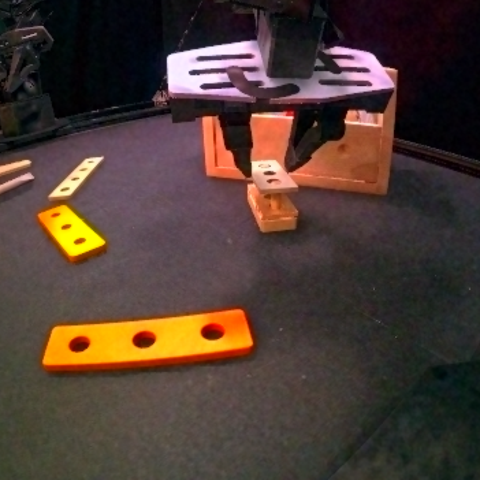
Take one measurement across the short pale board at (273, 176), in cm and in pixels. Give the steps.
True size: about 3.1 cm
Edge pixels: (251, 178), (288, 175)
Size in the image = sqrt((288 - 251)^2 + (178 - 175)^2) = 37 px
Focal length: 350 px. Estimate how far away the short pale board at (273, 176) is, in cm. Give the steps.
Distance = focal length * true size / size in the image = 350 * 3.1 / 37 = 29.3 cm
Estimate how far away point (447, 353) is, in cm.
14.8
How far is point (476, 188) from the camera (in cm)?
35.0
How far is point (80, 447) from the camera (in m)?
0.114
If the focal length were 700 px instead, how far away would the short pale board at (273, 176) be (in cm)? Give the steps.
Distance = focal length * true size / size in the image = 700 * 3.1 / 37 = 58.6 cm
